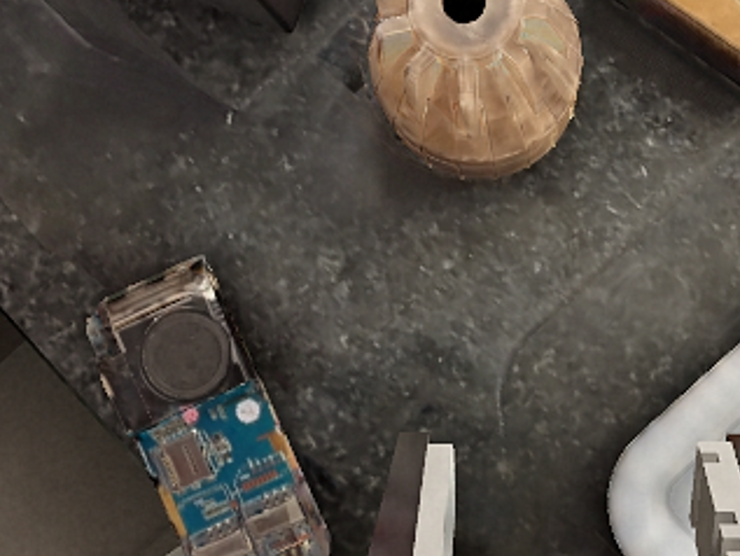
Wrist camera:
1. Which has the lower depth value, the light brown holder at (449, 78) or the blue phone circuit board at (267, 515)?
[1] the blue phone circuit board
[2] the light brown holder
2
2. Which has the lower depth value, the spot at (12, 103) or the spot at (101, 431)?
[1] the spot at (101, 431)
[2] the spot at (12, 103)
2
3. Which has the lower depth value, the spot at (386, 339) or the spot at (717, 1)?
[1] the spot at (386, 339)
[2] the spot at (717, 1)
2
